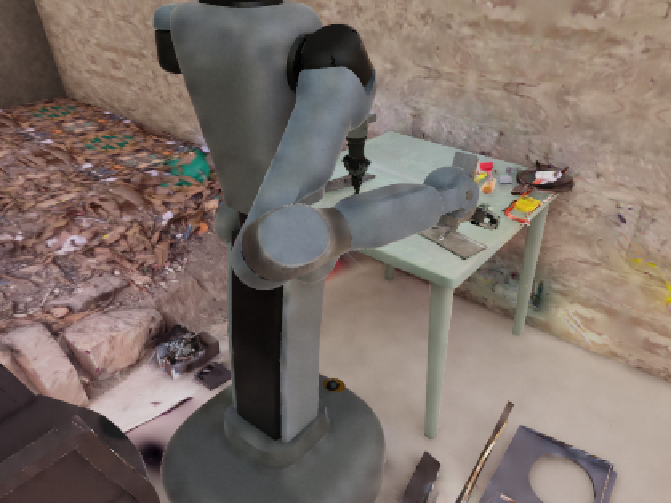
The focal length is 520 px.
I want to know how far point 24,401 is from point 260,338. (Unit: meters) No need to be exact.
0.7 meters
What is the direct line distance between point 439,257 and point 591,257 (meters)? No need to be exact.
0.9 meters
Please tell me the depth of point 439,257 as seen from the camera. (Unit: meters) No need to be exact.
1.4 meters
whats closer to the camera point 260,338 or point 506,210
point 260,338
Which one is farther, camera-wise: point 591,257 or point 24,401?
point 591,257
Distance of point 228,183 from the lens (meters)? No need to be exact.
1.1 meters
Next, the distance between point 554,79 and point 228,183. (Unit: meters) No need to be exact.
1.2 meters
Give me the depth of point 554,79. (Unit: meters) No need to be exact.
1.7 meters
